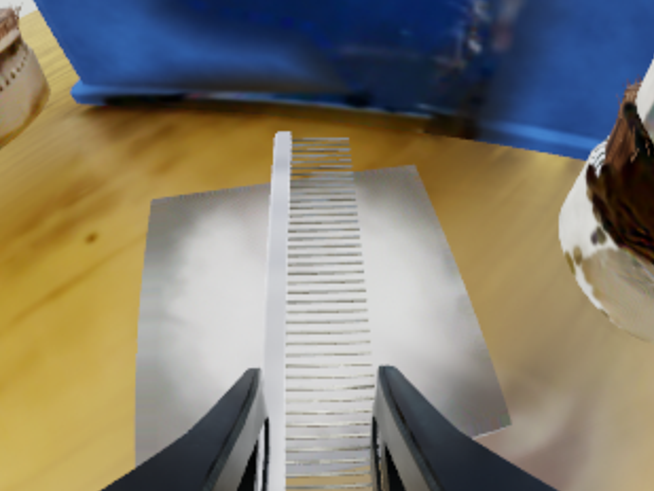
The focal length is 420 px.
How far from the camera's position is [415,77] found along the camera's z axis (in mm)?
172

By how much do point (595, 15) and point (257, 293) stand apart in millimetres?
169

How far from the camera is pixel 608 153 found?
0.127m

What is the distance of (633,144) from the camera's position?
0.107 metres

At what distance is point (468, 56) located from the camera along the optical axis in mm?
158

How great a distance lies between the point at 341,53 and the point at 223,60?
5.6cm

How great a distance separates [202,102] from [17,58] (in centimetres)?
12.1

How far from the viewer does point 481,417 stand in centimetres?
10.8

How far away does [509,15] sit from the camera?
5.45 inches

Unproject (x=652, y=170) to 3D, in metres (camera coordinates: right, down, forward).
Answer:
(0.099, -0.020, 0.100)

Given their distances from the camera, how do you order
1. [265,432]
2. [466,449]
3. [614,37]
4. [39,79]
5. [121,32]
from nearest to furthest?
[466,449] → [265,432] → [614,37] → [121,32] → [39,79]

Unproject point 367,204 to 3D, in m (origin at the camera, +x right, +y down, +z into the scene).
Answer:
(0.015, -0.015, 0.153)

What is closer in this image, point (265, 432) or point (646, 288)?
point (265, 432)

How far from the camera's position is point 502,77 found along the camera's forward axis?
16.4 centimetres

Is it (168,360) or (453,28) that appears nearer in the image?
(168,360)

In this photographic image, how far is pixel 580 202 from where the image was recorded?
0.454 ft

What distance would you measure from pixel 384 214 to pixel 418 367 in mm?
57

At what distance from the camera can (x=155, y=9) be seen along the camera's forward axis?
0.156 metres

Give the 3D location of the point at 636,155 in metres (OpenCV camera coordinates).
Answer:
(0.098, -0.026, 0.107)

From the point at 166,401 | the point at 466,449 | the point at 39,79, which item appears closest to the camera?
the point at 466,449

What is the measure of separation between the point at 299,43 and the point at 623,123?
13.3 cm

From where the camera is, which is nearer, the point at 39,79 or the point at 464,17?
the point at 464,17

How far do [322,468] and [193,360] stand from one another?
1.91 inches
